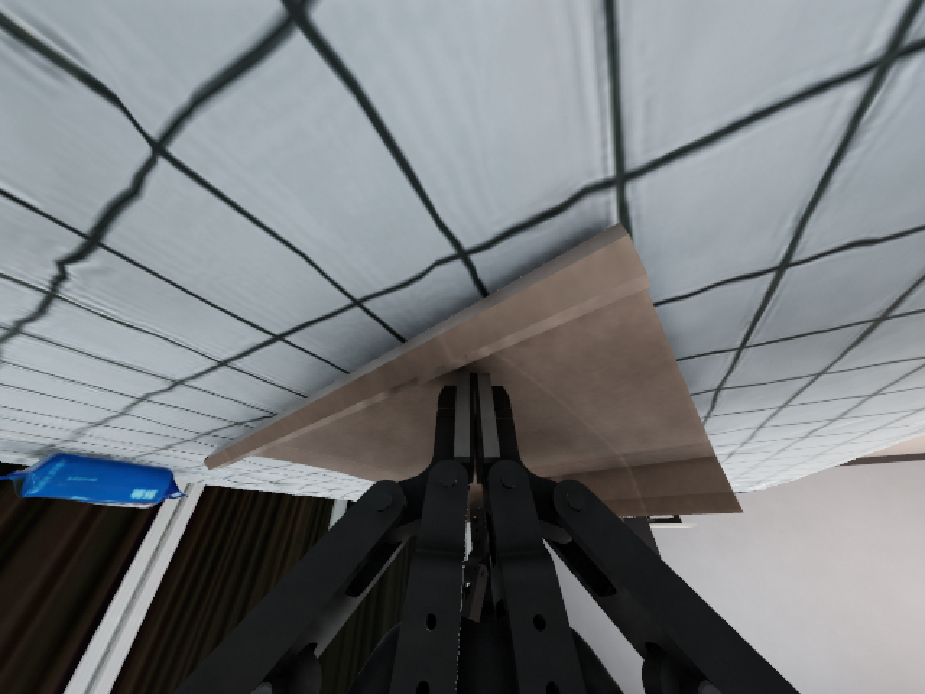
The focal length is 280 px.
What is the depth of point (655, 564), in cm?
6.8
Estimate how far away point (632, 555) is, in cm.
6.9
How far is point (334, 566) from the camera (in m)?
0.068
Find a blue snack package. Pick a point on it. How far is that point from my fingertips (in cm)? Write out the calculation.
Where the fingertips would meet: pixel (473, 399), depth ≈ 11.7 cm
Blue snack package: pixel (145, 490), depth ≈ 26.2 cm
Forward = object depth − fingertip depth = 26.2 − 11.7 = 14.5 cm
Right of the fingertips ≈ -30.1 cm
Down from the fingertips ≈ 11.3 cm
Straight-line distance = √(forward² + right² + down²) = √(14.5² + (-30.1)² + 11.3²) = 35.3 cm
